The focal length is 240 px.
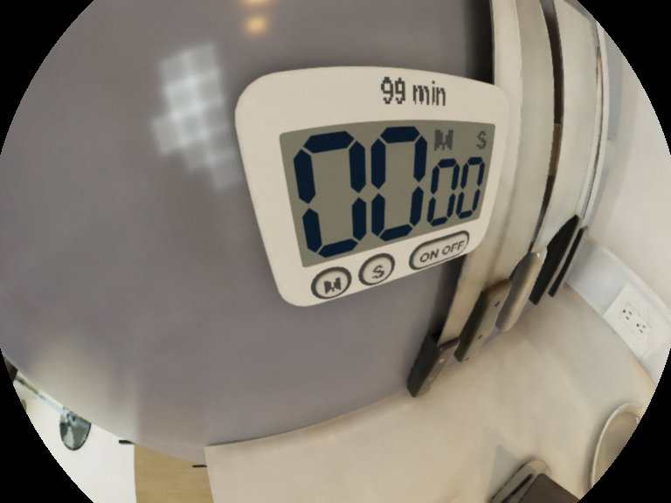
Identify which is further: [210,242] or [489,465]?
[489,465]

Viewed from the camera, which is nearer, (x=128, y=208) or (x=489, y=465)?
(x=128, y=208)

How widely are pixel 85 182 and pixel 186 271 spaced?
50 millimetres

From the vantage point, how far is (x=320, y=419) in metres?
0.215

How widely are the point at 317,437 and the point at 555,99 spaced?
35.7cm

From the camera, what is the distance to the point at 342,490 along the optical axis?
0.155 m

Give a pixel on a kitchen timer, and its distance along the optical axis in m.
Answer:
[354,166], 0.050 m

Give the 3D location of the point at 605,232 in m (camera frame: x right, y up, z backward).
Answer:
(0.448, 0.031, -0.215)

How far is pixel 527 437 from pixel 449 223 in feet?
0.969

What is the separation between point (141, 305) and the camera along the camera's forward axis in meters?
0.077

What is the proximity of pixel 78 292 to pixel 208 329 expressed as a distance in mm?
67

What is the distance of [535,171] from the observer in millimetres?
89

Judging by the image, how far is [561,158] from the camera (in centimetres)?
8.9

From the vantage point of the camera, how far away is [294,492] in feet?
0.506

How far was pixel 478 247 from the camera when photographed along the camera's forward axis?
3.94 inches

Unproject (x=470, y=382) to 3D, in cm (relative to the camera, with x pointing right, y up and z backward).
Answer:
(16.3, -15.8, -22.8)

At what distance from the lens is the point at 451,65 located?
6.2cm

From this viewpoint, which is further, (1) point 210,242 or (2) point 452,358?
(2) point 452,358
